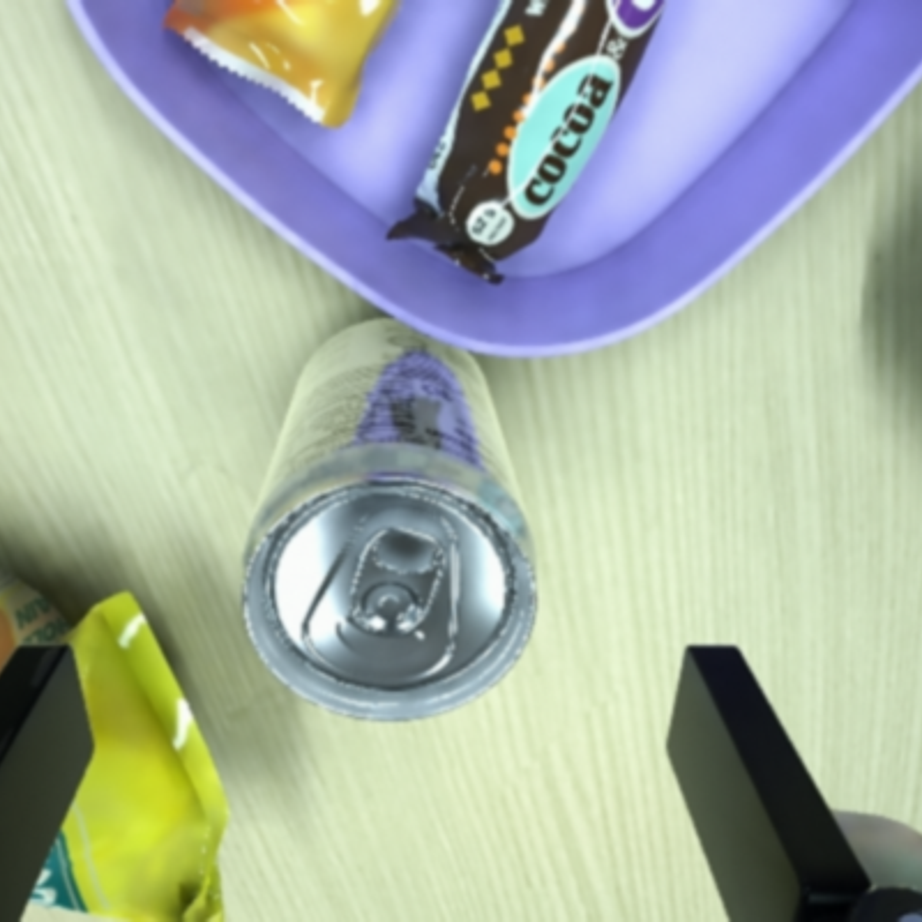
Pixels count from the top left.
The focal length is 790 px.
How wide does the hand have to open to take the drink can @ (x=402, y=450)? 5.1 cm
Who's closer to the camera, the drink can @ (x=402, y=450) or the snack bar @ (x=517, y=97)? The drink can
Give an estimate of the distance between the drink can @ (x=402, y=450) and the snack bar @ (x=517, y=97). 9.0 cm
